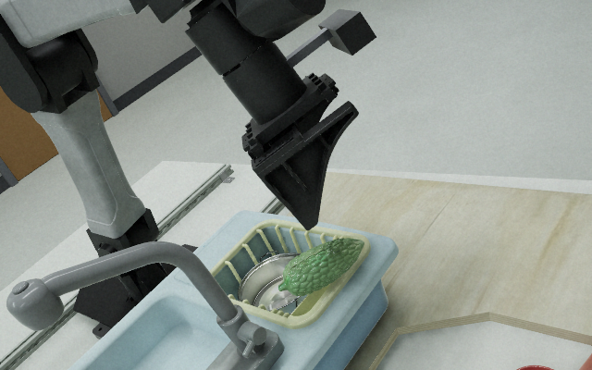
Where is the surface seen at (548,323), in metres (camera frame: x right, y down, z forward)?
(0.256, 0.140, 0.563)

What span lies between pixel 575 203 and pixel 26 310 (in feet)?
2.030

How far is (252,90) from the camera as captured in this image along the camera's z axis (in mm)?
477

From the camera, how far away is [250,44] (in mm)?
464

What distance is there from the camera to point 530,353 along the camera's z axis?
0.555m

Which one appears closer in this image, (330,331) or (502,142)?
(330,331)

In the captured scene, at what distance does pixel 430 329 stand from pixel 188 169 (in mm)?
744

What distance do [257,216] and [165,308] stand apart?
0.171 meters

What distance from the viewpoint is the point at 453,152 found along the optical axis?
228.0 centimetres

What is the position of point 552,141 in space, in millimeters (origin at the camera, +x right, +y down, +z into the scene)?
(971, -166, 2101)

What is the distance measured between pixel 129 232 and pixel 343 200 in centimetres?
32.9

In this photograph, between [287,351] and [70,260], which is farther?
[70,260]

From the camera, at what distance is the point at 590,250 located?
0.622 metres

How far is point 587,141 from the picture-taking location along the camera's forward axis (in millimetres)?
2020

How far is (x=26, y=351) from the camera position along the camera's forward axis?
2.817 feet

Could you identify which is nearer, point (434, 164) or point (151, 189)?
point (151, 189)

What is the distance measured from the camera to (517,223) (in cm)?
69.9

